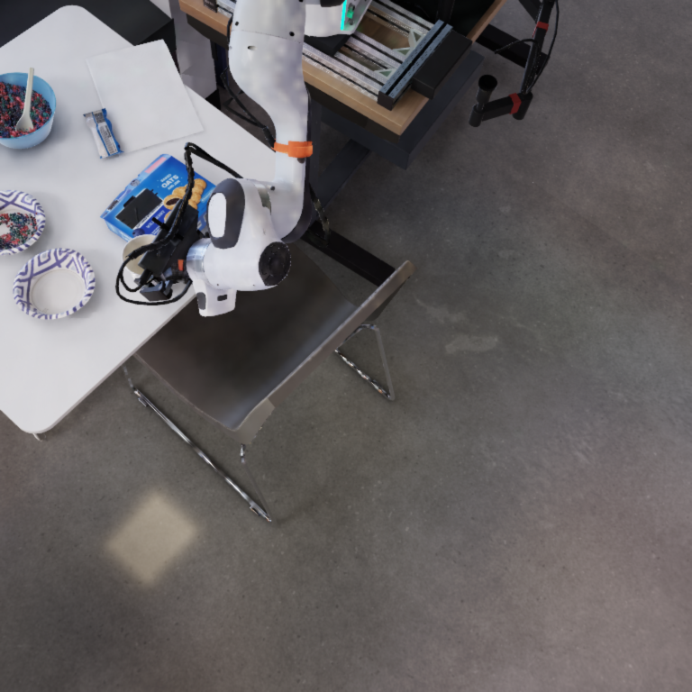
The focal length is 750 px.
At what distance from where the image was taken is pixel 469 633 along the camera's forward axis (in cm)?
198.5

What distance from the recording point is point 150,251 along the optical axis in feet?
3.960

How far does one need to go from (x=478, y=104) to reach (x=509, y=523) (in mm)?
1282

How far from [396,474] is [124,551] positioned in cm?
76.9

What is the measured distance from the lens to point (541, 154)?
8.646 feet

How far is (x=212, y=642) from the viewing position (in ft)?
6.323

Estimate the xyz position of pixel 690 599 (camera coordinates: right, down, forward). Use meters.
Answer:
(0.951, 0.700, 2.066)

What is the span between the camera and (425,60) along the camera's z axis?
167.0 cm

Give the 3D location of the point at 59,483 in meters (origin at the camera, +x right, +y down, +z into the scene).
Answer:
(-0.788, 0.377, 2.056)

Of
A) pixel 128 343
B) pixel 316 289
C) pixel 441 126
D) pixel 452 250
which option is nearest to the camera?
pixel 128 343

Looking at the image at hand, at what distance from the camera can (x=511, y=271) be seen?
2437 millimetres

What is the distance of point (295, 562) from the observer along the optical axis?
2.022 metres

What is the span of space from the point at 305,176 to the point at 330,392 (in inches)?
41.93

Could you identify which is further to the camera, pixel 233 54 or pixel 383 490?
pixel 383 490

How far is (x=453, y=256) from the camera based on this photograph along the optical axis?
2442mm

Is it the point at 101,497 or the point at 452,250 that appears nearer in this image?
the point at 101,497

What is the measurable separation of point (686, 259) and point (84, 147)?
1.932 metres
